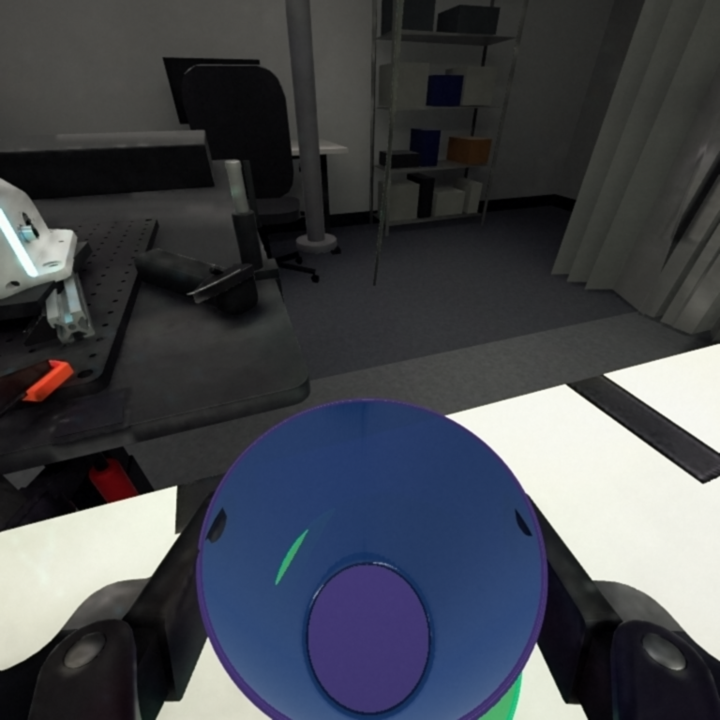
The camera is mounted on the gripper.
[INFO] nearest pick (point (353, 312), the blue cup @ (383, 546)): the blue cup @ (383, 546)
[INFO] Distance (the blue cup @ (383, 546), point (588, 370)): 176.0 cm
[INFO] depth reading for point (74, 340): 31.1 cm
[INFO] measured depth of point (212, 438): 126.7 cm
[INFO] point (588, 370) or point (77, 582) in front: point (77, 582)
